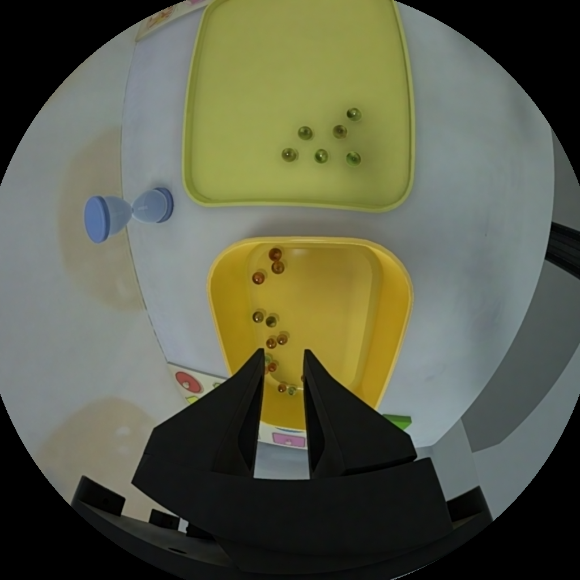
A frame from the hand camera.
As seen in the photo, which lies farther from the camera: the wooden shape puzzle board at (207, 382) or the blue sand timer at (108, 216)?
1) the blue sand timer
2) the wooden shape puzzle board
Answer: 2
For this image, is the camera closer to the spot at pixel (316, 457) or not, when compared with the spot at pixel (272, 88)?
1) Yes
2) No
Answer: 1
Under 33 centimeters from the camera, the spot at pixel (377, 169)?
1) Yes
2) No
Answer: 1
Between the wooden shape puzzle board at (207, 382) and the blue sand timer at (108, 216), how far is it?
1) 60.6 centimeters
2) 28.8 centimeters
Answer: 2
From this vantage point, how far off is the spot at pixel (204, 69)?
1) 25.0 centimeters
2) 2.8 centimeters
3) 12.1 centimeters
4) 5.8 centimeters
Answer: 3
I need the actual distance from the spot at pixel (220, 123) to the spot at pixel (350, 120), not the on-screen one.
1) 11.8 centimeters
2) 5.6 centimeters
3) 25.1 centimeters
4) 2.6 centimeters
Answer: 1
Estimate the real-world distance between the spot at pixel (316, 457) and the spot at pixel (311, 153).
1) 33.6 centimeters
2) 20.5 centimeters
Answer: 2
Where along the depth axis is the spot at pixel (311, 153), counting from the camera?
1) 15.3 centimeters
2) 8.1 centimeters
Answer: 1
